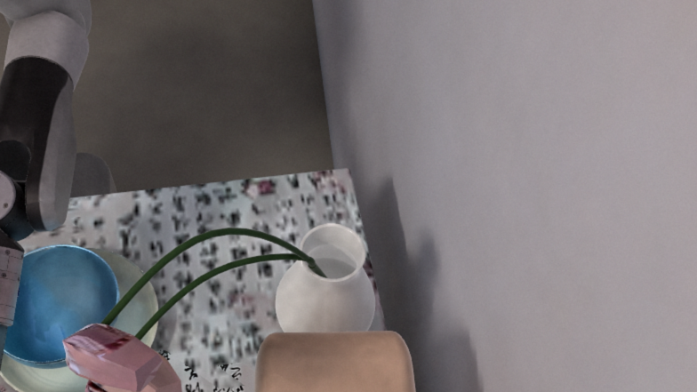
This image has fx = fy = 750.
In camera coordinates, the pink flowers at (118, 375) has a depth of 47.3 centimetres.
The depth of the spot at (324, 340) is 69.2 centimetres.
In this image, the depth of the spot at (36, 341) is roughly 89.0 centimetres.
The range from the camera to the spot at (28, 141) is 77.2 centimetres.
